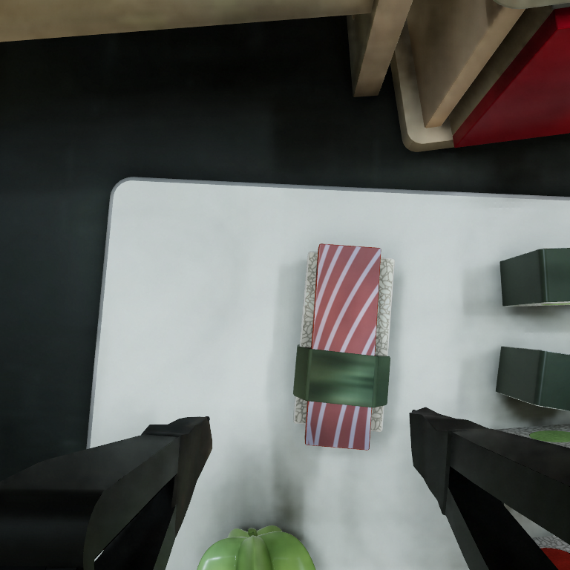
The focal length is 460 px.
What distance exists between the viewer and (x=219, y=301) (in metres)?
0.212

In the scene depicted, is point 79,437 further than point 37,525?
Yes

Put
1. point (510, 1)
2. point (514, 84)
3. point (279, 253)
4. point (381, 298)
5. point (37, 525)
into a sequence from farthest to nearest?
point (279, 253) → point (381, 298) → point (514, 84) → point (510, 1) → point (37, 525)

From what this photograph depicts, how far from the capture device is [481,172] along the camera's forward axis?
0.222 meters

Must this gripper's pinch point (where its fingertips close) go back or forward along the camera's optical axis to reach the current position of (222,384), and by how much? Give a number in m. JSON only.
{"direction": "forward", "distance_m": 0.060}

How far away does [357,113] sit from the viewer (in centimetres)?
22.7

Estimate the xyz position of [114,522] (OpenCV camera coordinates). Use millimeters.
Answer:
(-30, 41, 80)

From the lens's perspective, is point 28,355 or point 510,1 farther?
point 28,355

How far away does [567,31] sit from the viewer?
0.419ft

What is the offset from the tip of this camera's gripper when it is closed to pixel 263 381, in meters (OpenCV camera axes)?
(-0.017, 0.000, 0.059)

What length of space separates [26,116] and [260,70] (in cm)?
12.0

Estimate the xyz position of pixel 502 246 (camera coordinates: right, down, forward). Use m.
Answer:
(0.100, -0.018, 0.211)

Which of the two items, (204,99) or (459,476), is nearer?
(459,476)

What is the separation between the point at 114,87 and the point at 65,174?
0.050 m

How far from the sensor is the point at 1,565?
69mm

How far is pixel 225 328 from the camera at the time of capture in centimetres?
21.1

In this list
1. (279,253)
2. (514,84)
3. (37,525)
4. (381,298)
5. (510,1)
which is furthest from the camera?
(279,253)

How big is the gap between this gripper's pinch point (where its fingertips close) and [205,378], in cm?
7.4

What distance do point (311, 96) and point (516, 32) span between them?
102mm

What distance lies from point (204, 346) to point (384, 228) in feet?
0.324

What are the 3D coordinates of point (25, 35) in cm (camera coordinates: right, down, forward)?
(-9.7, -9.3, 17.2)

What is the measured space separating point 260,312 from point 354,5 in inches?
5.03

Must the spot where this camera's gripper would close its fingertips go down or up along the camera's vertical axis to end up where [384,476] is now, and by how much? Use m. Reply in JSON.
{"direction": "down", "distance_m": 0.041}

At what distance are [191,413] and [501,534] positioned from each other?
13.6 centimetres

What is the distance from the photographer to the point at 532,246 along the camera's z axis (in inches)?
8.29

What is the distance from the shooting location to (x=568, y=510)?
0.076 meters

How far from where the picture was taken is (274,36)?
23.1cm
